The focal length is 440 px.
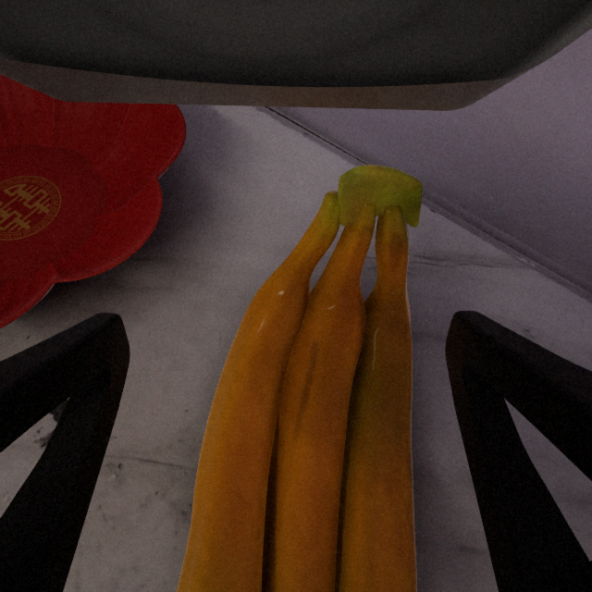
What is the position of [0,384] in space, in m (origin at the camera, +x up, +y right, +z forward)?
(-0.014, -0.047, 0.069)

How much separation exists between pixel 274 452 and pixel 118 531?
9.1 centimetres

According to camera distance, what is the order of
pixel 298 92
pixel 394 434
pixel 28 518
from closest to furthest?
pixel 298 92 → pixel 28 518 → pixel 394 434

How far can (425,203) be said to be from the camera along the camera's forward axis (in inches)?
13.04

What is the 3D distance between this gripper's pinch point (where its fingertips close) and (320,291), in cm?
11.5

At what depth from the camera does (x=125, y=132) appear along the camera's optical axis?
31.9 centimetres

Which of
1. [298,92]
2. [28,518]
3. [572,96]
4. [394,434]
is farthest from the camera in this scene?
[572,96]

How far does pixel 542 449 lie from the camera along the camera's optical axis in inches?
9.77

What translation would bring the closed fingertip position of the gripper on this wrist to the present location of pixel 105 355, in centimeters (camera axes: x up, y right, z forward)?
(-0.4, -4.2, -1.1)

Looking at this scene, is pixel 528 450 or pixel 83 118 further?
pixel 83 118

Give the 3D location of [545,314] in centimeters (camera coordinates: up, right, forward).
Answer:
(-1.3, 16.6, 29.0)

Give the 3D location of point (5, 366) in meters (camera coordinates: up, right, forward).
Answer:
(-0.012, -0.051, 0.076)

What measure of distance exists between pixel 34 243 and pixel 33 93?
132 millimetres

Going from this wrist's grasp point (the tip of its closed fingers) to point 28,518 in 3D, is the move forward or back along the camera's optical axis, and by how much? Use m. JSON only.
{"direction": "back", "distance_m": 0.025}

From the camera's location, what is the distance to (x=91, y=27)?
20mm

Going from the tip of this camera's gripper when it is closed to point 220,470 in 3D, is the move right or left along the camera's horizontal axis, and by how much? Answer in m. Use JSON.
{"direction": "left", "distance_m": 0.030}

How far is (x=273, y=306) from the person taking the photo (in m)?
0.224

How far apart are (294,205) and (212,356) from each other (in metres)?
0.130

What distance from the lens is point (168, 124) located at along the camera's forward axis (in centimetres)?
29.9

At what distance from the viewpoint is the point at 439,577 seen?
0.709 ft

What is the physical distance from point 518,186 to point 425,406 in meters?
0.170

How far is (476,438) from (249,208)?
0.256 meters

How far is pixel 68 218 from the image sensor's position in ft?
1.007

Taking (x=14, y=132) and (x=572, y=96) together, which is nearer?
(x=572, y=96)

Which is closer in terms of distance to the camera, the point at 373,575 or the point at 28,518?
the point at 28,518

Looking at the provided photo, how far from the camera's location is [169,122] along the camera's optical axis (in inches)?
11.75

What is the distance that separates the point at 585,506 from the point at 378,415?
0.127 m
